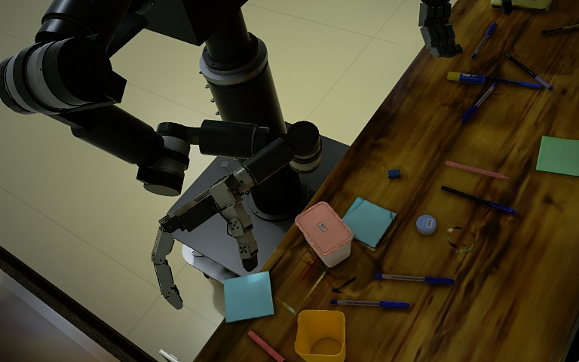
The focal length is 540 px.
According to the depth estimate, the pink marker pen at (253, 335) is 1.0 m from the camera.
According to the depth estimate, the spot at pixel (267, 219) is 1.7 m from the camera.
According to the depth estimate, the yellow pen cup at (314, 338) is 1.0 m from the camera.
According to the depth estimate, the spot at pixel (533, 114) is 1.2 m from the camera.
